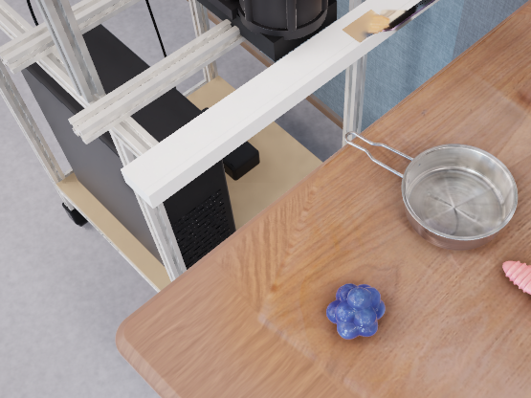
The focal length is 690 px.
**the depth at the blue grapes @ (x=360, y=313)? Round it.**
The depth at the blue grapes @ (x=360, y=313) is 21 in.

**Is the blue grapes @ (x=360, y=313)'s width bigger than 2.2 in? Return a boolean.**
false

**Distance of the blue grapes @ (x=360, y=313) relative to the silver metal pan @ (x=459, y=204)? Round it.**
The vector from the silver metal pan @ (x=459, y=204) to the blue grapes @ (x=360, y=313) has a length of 6 in.

